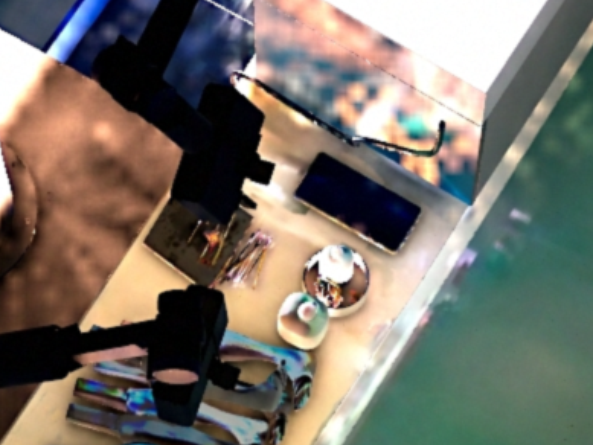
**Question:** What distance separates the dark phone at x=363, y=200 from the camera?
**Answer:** ~15.5 feet.

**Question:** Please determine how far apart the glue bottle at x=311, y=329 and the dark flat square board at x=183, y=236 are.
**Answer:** ~0.7 feet.

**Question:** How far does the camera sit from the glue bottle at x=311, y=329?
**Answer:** ~15.1 feet.

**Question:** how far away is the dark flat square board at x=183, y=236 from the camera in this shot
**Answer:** ~15.4 feet.

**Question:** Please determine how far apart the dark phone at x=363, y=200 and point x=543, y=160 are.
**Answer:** ~0.8 feet.

